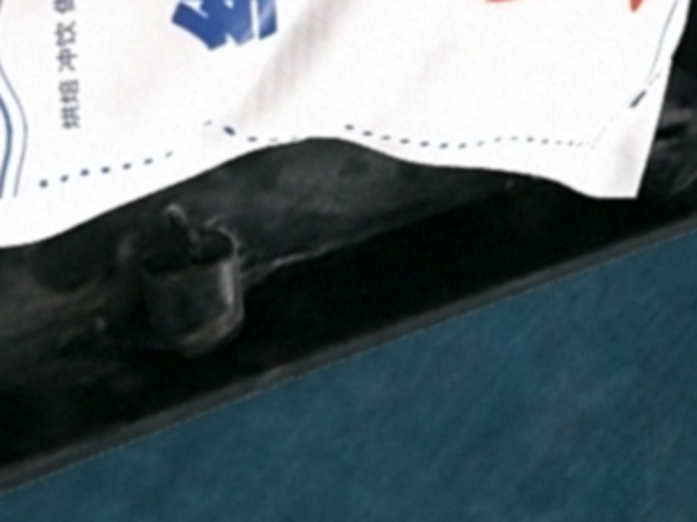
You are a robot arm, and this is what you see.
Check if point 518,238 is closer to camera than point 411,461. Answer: yes
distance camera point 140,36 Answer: Looks like 21.1 cm.
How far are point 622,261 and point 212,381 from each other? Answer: It comes to 14.2 cm.
